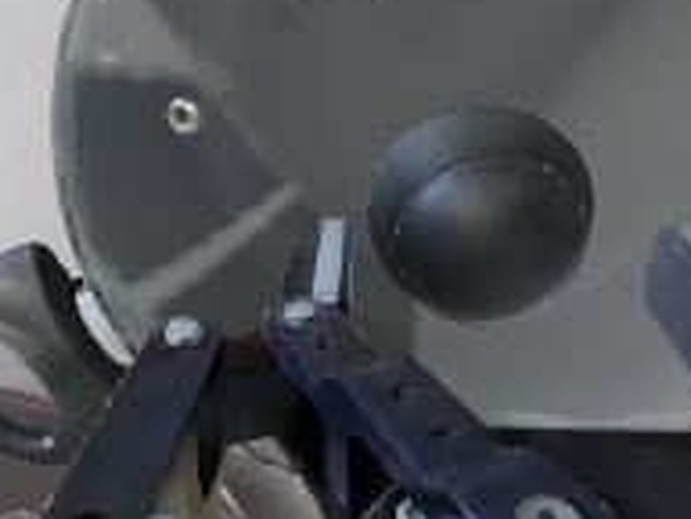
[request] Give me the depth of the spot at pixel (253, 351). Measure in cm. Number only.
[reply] 11.8
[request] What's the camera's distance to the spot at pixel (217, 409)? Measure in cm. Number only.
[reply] 11.4
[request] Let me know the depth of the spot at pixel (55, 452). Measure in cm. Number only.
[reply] 25.9
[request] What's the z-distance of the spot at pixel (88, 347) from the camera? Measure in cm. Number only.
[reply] 24.9
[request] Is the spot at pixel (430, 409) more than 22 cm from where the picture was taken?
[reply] No.
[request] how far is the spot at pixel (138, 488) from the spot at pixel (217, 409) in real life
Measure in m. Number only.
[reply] 0.029
